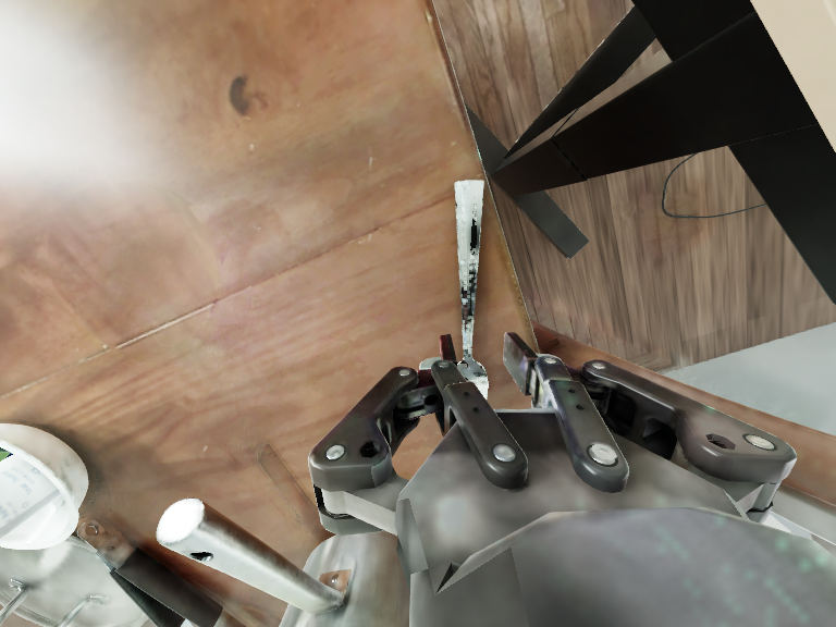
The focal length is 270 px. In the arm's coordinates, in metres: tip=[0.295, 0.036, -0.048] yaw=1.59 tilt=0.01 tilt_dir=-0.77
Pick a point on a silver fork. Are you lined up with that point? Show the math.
Silver fork: at (471, 200)
Spot straight below the gripper: (470, 332)
Offset right in the picture ≈ -0.001 m
Offset up in the picture ≈ 0.089 m
Picture right, in the arm's axes = (cos(yaw), sin(yaw)) = (cos(1.59), sin(1.59)) = (-0.019, 1.000)
Picture up, in the arm's axes = (-sin(yaw), cos(yaw)) = (-1.000, -0.019)
Move = offset right × picture right + offset up × picture up = -0.001 × (-0.019, 1.000) + 0.089 × (-1.000, -0.019) = (-0.089, -0.003) m
Target = tip + move = (0.295, 0.036) + (-0.089, -0.003) = (0.206, 0.033) m
Distance to move = √((-0.089)² + (-0.003)²) = 0.089 m
Lined up (within 0.02 m)? 0.089 ≥ 0.02, so no
